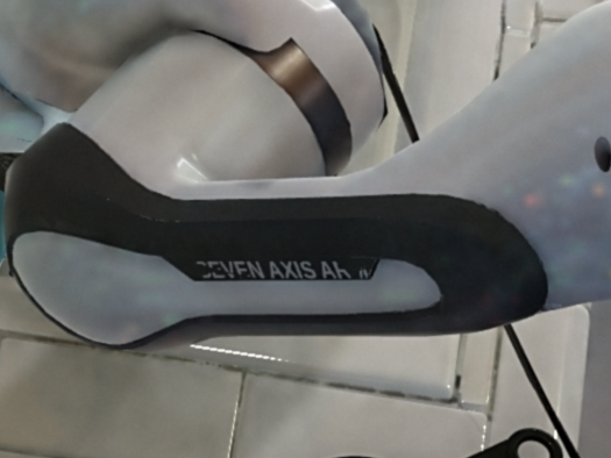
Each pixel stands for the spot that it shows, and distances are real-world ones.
[request] how far is it the point at (x=343, y=257) to the point at (x=142, y=62)
[reply] about 164 millimeters
[request] Let me check the distance from the point at (x=109, y=227) to the point at (x=75, y=263).
[reply] about 26 millimeters
[request] Find the distance between the point at (x=51, y=183) and the camera.
[reply] about 1105 millimeters
[request] Where along the depth axis is the point at (x=431, y=291), counting from the camera?
[reply] about 1019 millimeters
[request] Is the point at (x=75, y=263) more distant from the camera than 2000 millimeters? True or false?
[reply] false
[request] How distant is the point at (x=431, y=291) from the point at (x=51, y=183)?
[reply] about 172 millimeters
